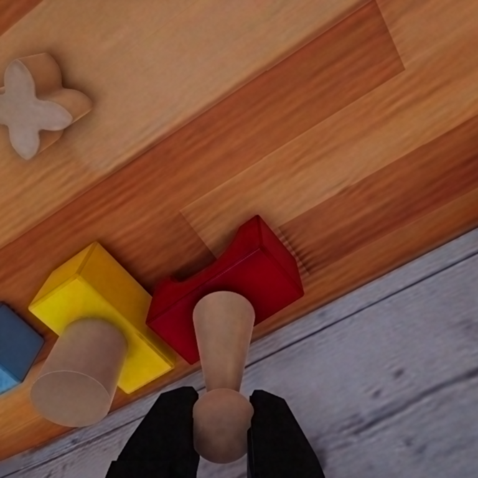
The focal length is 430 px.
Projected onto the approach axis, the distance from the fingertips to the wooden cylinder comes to 1.7 centimeters.
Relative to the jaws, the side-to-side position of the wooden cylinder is 5.3 centimeters to the left.
